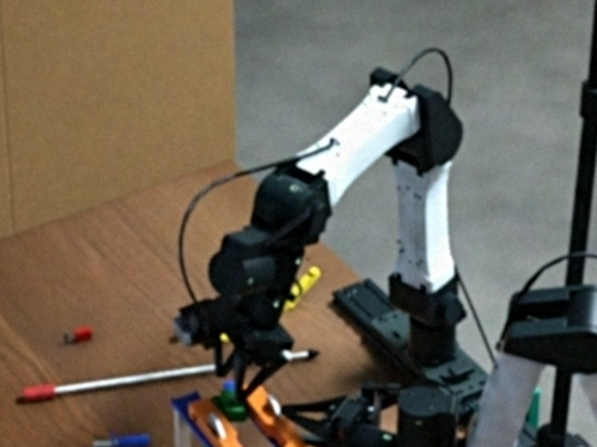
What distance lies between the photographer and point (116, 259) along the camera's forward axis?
4723mm

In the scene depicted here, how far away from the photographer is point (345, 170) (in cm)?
411.8

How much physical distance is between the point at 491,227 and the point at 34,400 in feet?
5.67

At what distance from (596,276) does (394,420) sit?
5.074ft

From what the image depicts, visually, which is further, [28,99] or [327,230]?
[327,230]

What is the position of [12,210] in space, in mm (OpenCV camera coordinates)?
(-393, -17, 4746)

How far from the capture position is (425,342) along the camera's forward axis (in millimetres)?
4457

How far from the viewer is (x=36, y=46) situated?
4622mm

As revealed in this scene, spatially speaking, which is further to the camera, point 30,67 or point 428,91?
point 30,67

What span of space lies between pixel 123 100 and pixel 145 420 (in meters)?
0.53

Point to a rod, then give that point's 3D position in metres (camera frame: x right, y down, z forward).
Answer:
[29,396], at (-0.348, 0.224, 4.459)

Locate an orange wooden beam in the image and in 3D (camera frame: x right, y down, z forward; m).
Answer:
(206, 412), at (-0.112, 0.230, 4.177)

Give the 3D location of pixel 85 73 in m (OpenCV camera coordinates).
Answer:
(-0.289, -0.204, 4.692)

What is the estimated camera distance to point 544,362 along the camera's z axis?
3.94 meters

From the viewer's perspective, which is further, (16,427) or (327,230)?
(327,230)

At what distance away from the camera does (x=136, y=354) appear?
4.55m

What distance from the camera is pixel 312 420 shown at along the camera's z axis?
4.12 meters

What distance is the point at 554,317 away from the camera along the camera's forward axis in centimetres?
400.3

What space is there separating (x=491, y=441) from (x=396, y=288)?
41.5 cm
